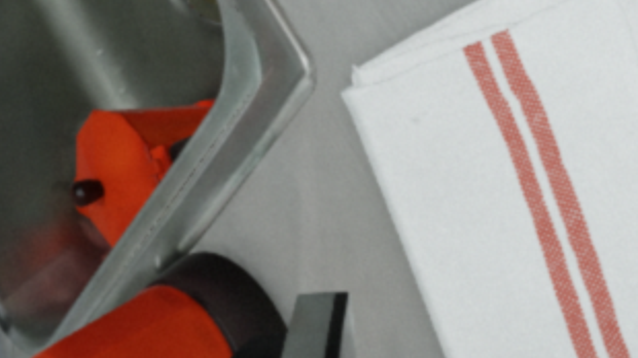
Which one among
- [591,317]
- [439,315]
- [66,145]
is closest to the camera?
[591,317]

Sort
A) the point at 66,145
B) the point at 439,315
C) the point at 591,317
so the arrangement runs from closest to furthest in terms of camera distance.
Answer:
the point at 591,317 → the point at 439,315 → the point at 66,145

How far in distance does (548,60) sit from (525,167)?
4.4 centimetres

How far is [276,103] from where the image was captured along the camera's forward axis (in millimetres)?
575

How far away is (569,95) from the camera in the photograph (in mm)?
448

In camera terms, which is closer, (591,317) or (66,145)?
(591,317)

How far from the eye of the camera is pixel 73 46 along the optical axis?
39.34 inches

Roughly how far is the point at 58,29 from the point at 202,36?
5.93 inches

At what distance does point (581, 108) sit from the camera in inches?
17.54

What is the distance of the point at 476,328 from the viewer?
0.51 metres

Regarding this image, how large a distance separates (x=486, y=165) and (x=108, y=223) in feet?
1.47

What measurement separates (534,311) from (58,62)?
596 mm

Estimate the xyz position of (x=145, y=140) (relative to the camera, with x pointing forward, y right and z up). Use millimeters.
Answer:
(836, -116, 25)

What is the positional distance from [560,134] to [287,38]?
0.15m

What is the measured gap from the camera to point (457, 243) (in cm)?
50.9

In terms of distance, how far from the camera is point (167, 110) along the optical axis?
88.3 cm

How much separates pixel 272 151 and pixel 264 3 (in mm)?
73

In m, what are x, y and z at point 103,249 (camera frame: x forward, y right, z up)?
(0.919, -0.157, -0.052)

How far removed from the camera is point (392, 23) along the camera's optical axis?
0.51 meters

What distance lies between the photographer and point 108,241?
899 millimetres

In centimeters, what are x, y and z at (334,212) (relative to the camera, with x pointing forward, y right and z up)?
(57.2, 0.7, -1.5)
